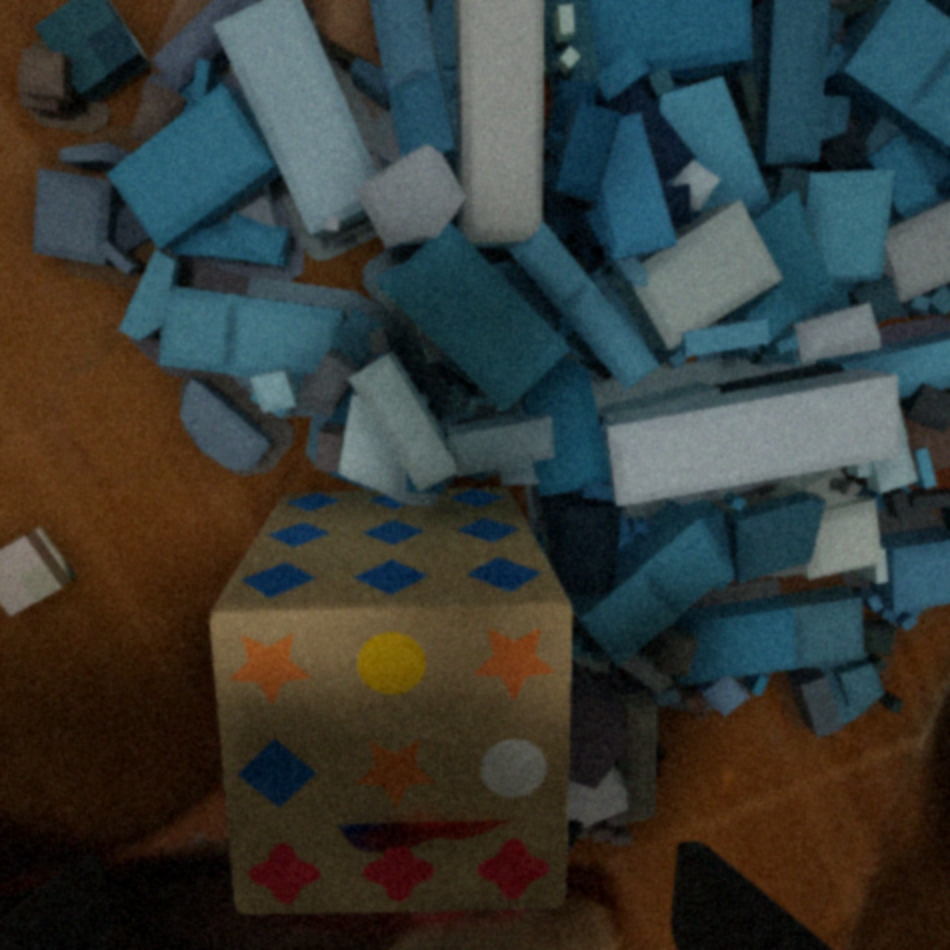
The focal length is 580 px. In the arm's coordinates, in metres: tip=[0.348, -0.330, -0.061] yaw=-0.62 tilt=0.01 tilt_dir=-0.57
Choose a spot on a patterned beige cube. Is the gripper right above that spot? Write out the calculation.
Patterned beige cube: pixel (451, 693)
Spot straight below the gripper: (391, 790)
Gap right in the image ~ 0.009 m
Gap up in the image ~ 0.016 m
Image right, in the arm's axes = (cos(yaw), sin(yaw)) = (cos(-0.62), sin(-0.62)) = (0.814, -0.581)
Image up, in the arm's axes = (-sin(yaw), cos(yaw)) = (0.581, 0.814)
Move = gap right * image right + gap up * image up = 0.009 * (0.814, -0.581) + 0.016 * (0.581, 0.814) = (0.017, 0.008) m
Target = tip + move = (0.348, -0.330) + (0.017, 0.008) = (0.365, -0.322) m
Distance to move = sqrt(0.017**2 + 0.008**2) = 0.019 m
Lined up (within 0.02 m)? 0.019 < 0.02, so yes
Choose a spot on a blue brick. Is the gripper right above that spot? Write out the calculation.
Blue brick: pixel (435, 275)
Spot straight below the gripper: (391, 790)
Gap right in the image ~ 0.008 m
Gap up in the image ~ 0.080 m
Image right, in the arm's axes = (cos(yaw), sin(yaw)) = (cos(-0.62), sin(-0.62)) = (0.814, -0.581)
Image up, in the arm's axes = (-sin(yaw), cos(yaw)) = (0.581, 0.814)
Move = gap right * image right + gap up * image up = 0.008 * (0.814, -0.581) + 0.080 * (0.581, 0.814) = (0.053, 0.060) m
Target = tip + move = (0.348, -0.330) + (0.053, 0.060) = (0.401, -0.270) m
Distance to move = sqrt(0.053**2 + 0.060**2) = 0.080 m
Lined up (within 0.02 m)? 0.080 >= 0.02, so no
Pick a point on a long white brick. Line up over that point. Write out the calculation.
Long white brick: pixel (787, 421)
Spot straight below the gripper: (391, 790)
Gap right in the image ~ 0.080 m
Gap up in the image ~ 0.052 m
Image right, in the arm's axes = (cos(yaw), sin(yaw)) = (cos(-0.62), sin(-0.62)) = (0.814, -0.581)
Image up, in the arm's axes = (-sin(yaw), cos(yaw)) = (0.581, 0.814)
Move = gap right * image right + gap up * image up = 0.080 * (0.814, -0.581) + 0.052 * (0.581, 0.814) = (0.095, -0.004) m
Target = tip + move = (0.348, -0.330) + (0.095, -0.004) = (0.443, -0.334) m
Distance to move = sqrt(0.095**2 + (-0.004)**2) = 0.095 m
Lined up before the move (within 0.02 m)? 0.095 >= 0.02, so no
